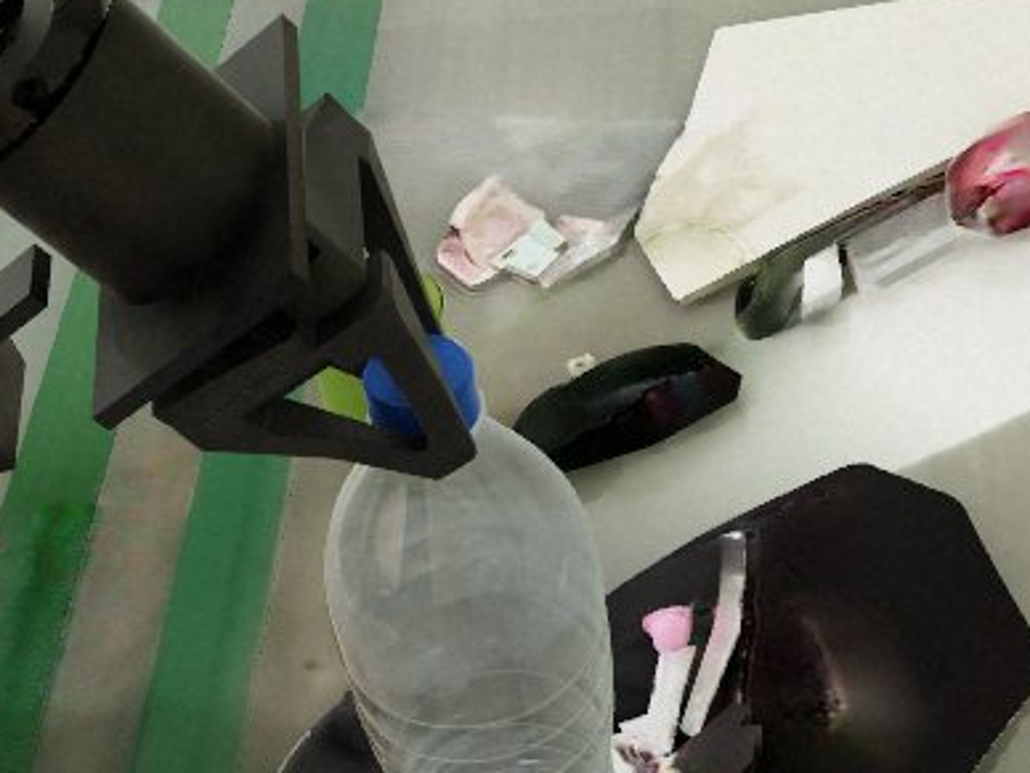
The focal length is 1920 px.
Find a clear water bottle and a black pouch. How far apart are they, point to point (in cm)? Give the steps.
Clear water bottle: pixel (489, 747), depth ≈ 58.0 cm
Black pouch: pixel (609, 399), depth ≈ 97.9 cm
Offset across the image ≈ 17.8 cm
Depth offset = 97.9 - 58.0 = 39.9 cm
Distance = sqrt(offset across the image^2 + depth offset^2) = sqrt(17.8^2 + 39.9^2) = 43.7 cm
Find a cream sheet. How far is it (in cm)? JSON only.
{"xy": [821, 104], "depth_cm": 112.6}
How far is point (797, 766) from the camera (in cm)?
83.7
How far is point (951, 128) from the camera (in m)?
1.087
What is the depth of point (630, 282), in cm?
107.7
